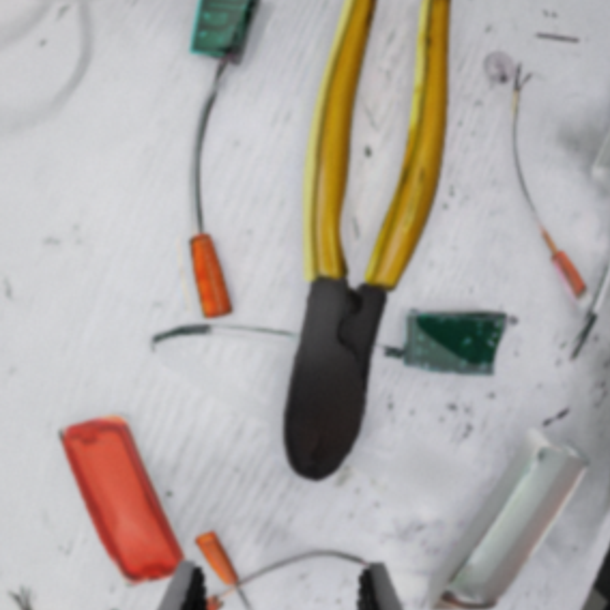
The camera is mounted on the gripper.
* **the grey driver case at pixel (486,542) camera distance:** 7.4 in.
* **the yellow handled cable cutters at pixel (316,411) depth from viewpoint:** 6.8 in.
* **depth of the small green board at pixel (432,344):** 6.7 in.
* **depth of pixel (510,477):** 7.0 in.
* **estimated depth of pixel (523,469):** 6.8 in.
* **pixel (430,168) distance to camera:** 6.6 in.
